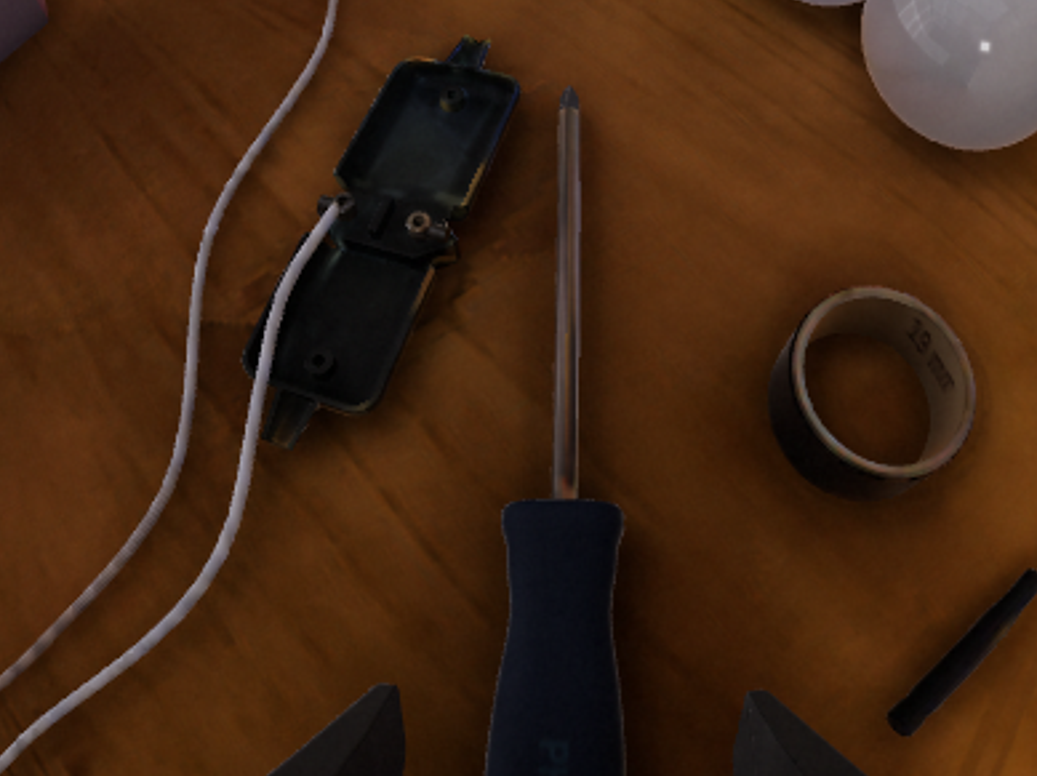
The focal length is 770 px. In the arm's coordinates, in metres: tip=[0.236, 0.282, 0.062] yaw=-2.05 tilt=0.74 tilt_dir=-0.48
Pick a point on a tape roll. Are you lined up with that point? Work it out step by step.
Tape roll: at (918, 340)
Where the gripper would land if it went straight down: (568, 717)
Gap right in the picture: about 0.076 m
Gap up in the picture: about 0.075 m
Picture right, in the arm's axes = (cos(yaw), sin(yaw)) = (cos(-2.05), sin(-2.05)) = (-0.461, -0.887)
Picture up, in the arm's axes = (-sin(yaw), cos(yaw)) = (0.887, -0.461)
Move = gap right * picture right + gap up * picture up = 0.076 * (-0.461, -0.887) + 0.075 * (0.887, -0.461) = (0.031, -0.102) m
Goal = tip + move = (0.236, 0.282) + (0.031, -0.102) = (0.267, 0.180) m
Length of the move = sqrt(0.031^2 + (-0.102)^2) = 0.107 m
Lined up (within 0.02 m)? 0.107 >= 0.02, so no
